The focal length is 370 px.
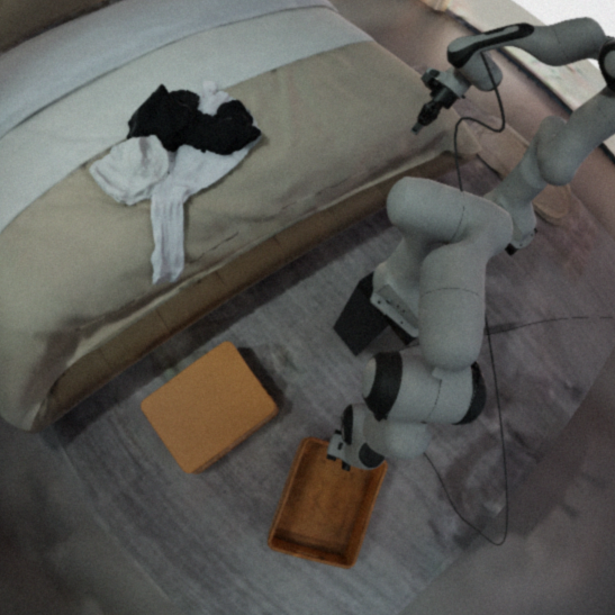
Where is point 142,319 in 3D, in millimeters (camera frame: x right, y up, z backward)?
(-517, -38, -1084)

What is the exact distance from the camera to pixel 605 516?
1.196m

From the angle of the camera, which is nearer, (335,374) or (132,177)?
(132,177)

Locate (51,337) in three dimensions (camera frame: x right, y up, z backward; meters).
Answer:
(-0.740, -0.085, -0.895)

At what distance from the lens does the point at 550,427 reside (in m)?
1.331

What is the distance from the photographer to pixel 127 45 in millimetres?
1157

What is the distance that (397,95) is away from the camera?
1.263 metres

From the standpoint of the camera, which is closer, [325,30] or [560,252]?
[325,30]

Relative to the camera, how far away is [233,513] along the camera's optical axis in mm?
1134

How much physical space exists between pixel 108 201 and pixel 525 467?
180.7 cm

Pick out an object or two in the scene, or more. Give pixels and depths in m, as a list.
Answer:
- brown rectangular rattan basket (329, 504): 1.167 m
- white shirt (166, 252): 0.987 m
- black clothes (182, 121): 0.959 m
- beige bedding (27, 278): 0.853 m
- white bunched cloth (142, 162): 0.932 m
- light brown basket (213, 386): 1.160 m

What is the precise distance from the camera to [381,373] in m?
0.545

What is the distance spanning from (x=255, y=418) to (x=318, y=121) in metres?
0.992

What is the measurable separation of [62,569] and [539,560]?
196.1 centimetres

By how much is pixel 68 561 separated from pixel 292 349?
1.253 m

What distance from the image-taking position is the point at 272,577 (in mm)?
1062

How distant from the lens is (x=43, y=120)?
3.361 ft

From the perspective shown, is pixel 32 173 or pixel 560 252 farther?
pixel 560 252
